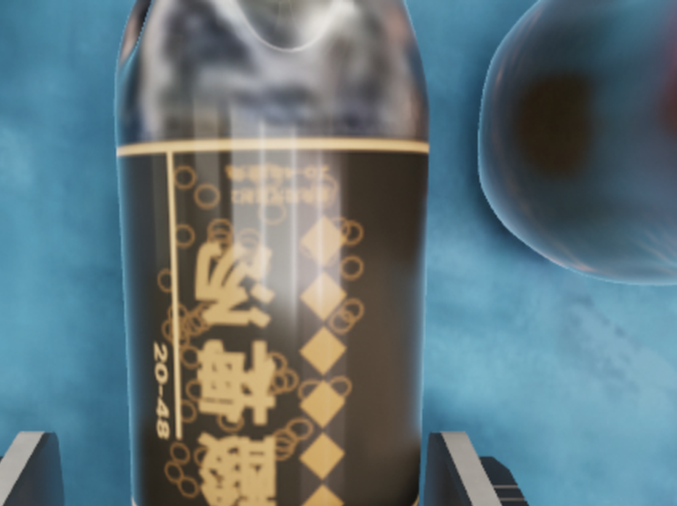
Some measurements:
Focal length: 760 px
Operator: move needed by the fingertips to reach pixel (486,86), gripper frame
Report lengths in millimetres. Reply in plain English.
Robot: Pixel (486,86) is 49 millimeters right, 77 millimeters up and 16 millimeters forward.
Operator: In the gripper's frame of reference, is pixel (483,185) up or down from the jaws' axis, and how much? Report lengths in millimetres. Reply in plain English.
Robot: The TCP, moving up or down in the gripper's frame to center on pixel (483,185), needs to go 56 millimeters up.
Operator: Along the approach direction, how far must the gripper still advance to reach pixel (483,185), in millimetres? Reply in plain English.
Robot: Estimated 19 millimeters.
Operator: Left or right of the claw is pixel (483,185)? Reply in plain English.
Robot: Right.
